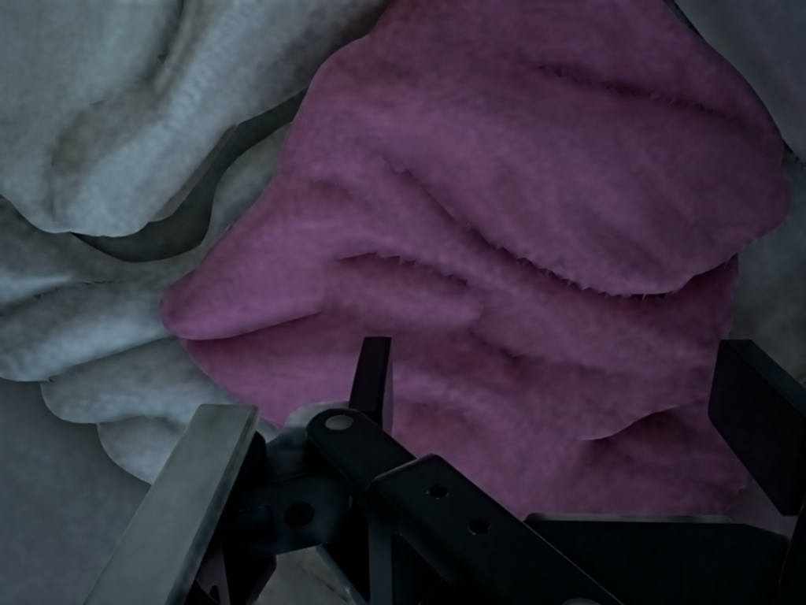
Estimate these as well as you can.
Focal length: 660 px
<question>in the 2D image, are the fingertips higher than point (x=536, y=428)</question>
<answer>yes</answer>
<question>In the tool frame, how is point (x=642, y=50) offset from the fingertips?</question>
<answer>right 1.1 inches / up 2.9 inches / forward 1.6 inches</answer>
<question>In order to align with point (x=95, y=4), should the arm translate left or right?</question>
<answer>left</answer>
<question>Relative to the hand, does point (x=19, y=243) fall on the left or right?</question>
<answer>left</answer>
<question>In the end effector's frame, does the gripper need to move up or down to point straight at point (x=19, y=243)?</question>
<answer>up</answer>
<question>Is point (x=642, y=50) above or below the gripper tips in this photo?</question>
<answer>above</answer>
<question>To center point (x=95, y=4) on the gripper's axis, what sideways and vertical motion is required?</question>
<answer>left 4.6 inches / up 3.4 inches</answer>
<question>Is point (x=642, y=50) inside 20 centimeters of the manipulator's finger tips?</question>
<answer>yes</answer>
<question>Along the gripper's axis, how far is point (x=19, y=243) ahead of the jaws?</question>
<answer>roughly 2.2 inches</answer>
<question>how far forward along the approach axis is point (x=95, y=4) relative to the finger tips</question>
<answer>roughly 1.1 inches</answer>
